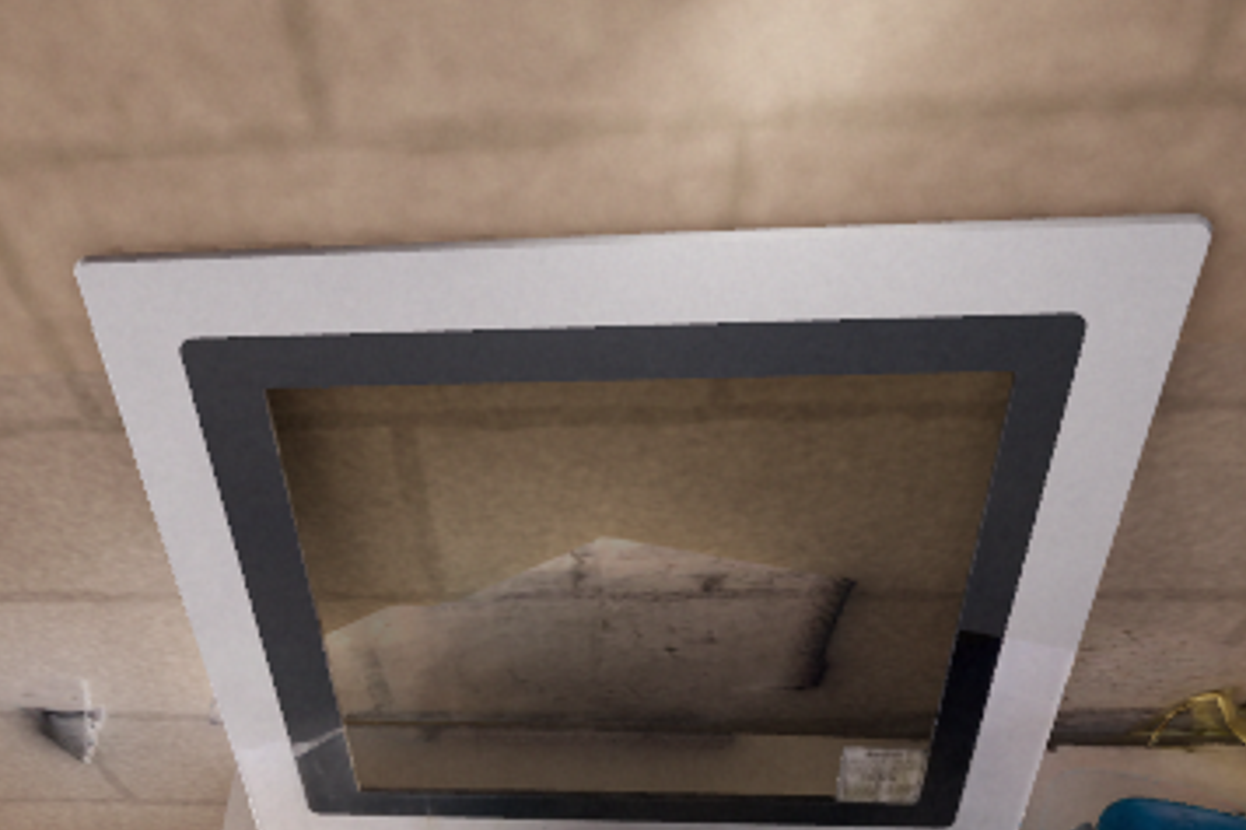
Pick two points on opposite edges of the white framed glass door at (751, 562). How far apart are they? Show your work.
Physical size ≈ 60.3 cm
Opposite edges: (179, 584), (1109, 549)
Size in the image = sqrt((1109 - 179)^2 + (584 - 549)^2) = 931 px
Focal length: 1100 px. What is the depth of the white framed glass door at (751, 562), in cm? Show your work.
Distance = focal length * physical size / size in the image = 1100 * 60.3 / 931 = 71.2 cm
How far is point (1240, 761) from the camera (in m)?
0.927
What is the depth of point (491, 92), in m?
0.528
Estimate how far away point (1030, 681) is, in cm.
74.4
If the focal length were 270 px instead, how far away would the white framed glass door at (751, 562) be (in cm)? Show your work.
Distance = focal length * physical size / size in the image = 270 * 60.3 / 931 = 17.5 cm
